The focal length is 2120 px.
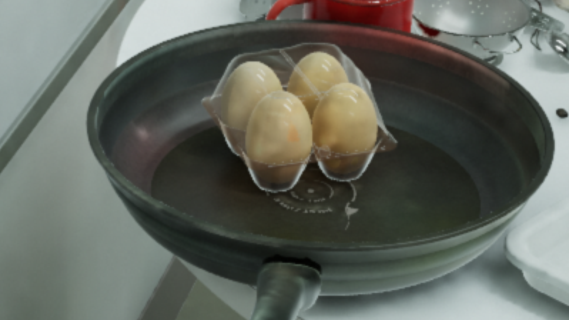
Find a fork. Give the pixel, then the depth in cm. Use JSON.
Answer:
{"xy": [254, 9], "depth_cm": 168.7}

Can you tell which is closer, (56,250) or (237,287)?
(237,287)

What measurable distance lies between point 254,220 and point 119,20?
76.0cm

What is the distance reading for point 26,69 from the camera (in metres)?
1.840

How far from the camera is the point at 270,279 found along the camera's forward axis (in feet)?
4.026

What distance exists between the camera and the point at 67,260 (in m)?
2.088

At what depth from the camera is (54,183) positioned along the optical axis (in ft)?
6.573

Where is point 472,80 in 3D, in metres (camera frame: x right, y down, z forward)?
(0.134, -0.056, 1.509)

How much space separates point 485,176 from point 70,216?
699mm

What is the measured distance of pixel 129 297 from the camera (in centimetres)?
234.9

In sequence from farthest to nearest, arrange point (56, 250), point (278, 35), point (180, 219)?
point (56, 250) > point (278, 35) > point (180, 219)

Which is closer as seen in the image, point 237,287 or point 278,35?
point 237,287

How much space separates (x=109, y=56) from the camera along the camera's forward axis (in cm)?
211.4

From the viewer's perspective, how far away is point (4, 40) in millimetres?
1771

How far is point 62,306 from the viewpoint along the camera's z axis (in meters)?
2.094

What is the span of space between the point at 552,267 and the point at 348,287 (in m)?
0.128

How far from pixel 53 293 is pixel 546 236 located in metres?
0.790

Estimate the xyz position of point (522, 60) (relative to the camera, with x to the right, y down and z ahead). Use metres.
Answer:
(0.183, -0.076, 1.638)
